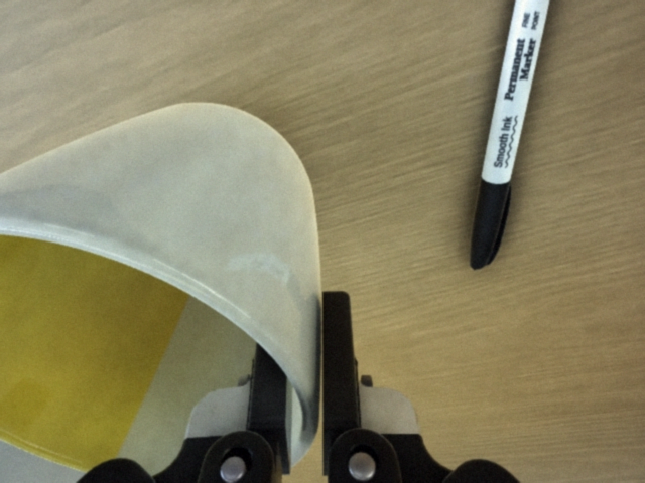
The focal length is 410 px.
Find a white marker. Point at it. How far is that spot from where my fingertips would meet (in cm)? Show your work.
Where the fingertips would meet: pixel (308, 313), depth ≈ 11.0 cm
White marker: pixel (509, 119), depth ≈ 16.2 cm
Forward = object depth − fingertip depth = 16.2 − 11.0 = 5.2 cm
Right of the fingertips ≈ 7.9 cm
Down from the fingertips ≈ -6.9 cm
Straight-line distance = √(forward² + right² + down²) = √(5.2² + 7.9² + (-6.9)²) = 11.7 cm
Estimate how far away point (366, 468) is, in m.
0.065
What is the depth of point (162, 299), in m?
0.162
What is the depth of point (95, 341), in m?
0.140
